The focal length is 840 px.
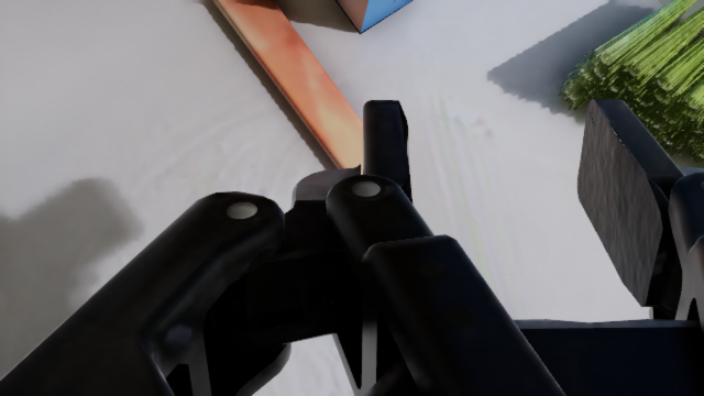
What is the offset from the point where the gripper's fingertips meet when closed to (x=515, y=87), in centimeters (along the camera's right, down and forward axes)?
(3.3, -2.9, 13.9)

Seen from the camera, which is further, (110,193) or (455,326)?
(110,193)

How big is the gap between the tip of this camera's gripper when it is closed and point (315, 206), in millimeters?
53

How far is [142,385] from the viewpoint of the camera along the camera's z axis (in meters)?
0.086

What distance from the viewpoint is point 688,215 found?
11.8cm

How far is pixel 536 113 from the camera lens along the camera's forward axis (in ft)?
1.015

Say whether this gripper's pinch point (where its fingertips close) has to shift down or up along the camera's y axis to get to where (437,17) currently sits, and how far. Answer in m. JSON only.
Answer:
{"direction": "up", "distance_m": 0.056}

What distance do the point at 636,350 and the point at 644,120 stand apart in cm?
22.1

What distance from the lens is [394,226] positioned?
115 mm

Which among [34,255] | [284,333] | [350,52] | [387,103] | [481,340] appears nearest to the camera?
[481,340]

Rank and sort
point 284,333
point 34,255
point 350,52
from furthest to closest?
point 350,52, point 34,255, point 284,333

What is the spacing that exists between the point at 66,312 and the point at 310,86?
0.371 ft

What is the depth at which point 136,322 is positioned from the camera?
96 millimetres

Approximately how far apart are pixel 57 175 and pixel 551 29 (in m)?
0.187

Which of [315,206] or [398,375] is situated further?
[315,206]

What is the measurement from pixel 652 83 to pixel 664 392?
0.210 m

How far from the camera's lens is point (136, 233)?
0.941ft

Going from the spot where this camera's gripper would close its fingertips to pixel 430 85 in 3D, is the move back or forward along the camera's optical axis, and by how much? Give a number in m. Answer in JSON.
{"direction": "forward", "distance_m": 0.136}

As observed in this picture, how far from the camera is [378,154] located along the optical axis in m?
0.142

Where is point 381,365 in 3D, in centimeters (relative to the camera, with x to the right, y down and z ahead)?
(0.4, 2.1, 10.6)

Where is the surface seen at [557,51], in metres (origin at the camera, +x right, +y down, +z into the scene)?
(0.077, -0.055, 0.315)

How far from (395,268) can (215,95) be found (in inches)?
8.38

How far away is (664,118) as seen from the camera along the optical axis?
295mm

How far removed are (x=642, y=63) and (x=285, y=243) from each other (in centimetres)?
19.6

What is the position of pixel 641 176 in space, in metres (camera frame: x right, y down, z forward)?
(0.047, -0.003, 0.136)

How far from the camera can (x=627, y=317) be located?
29.8cm
